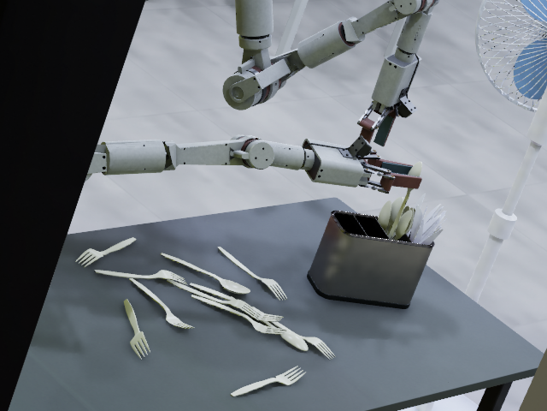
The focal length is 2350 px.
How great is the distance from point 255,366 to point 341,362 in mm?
177

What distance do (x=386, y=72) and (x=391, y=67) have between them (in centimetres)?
1.3

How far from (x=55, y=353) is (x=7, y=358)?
1.703 ft

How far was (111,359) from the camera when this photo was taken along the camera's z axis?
362.9cm

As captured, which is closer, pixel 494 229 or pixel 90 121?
pixel 90 121

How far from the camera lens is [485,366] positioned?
4026 millimetres

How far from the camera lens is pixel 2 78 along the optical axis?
2.775m

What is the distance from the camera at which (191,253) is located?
4.036 metres

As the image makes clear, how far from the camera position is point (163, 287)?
389.3 cm

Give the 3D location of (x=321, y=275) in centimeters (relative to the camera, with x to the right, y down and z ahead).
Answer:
(8.3, 12.0, 404.6)

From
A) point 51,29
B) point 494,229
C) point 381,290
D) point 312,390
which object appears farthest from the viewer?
point 494,229

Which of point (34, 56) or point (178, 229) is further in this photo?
point (178, 229)

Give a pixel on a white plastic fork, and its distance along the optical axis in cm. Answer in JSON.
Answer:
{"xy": [159, 275], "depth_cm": 390.3}

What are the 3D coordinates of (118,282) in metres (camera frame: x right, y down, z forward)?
(-0.254, 0.125, 3.856)

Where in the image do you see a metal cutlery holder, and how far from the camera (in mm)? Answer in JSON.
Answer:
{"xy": [382, 269], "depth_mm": 4053}

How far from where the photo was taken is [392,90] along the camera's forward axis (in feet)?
13.655

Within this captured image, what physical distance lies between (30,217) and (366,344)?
1.125 metres

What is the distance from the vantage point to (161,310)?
12.532 ft

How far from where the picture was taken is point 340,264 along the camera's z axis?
13.190ft
